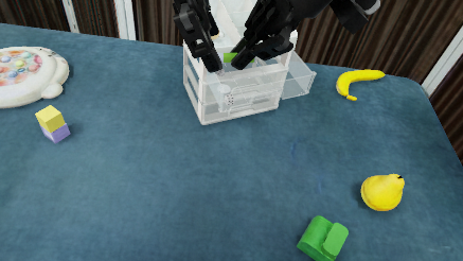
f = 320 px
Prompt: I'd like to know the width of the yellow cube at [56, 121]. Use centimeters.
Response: approx. 4.9 centimetres

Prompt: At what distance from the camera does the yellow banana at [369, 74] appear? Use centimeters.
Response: approx. 95.0 centimetres

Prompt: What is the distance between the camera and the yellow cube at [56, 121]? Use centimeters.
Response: approx. 66.0 centimetres

